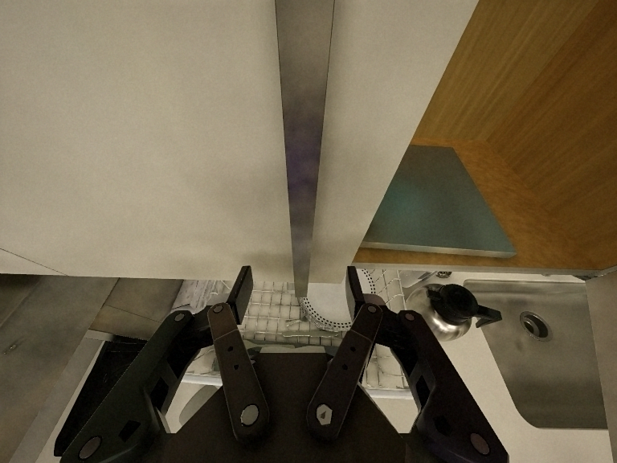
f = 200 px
1. I'm wondering how far the silver coffee carafe near [444, 330] is from pixel [284, 47]. Use cm. Leave out the unit.
71.0
2. The cupboard door near [17, 261] or the silver coffee carafe near [444, 330], farther from camera?
silver coffee carafe
3. How far off is pixel [276, 404] from the cupboard door near [17, 261] in cm? Leave out the unit.
33.6
4. How far away does the white wire dish rack near [389, 394] sit from the point where this was shot in cm? Leave out the unit.
45.0
5. Is pixel [57, 409] at a shallower depth than pixel [412, 41]? (yes/no)
No.
6. Depth estimate for pixel [471, 380], please. Use cm. Leave out the unit.
58.2
7. distance from the white wire dish rack near [389, 394] to pixel [18, 440] in cm? Leave out the unit.
59.9
8. I'm trying to figure out if pixel [284, 47] or pixel [18, 440] is closer to the camera. Which?
pixel [284, 47]
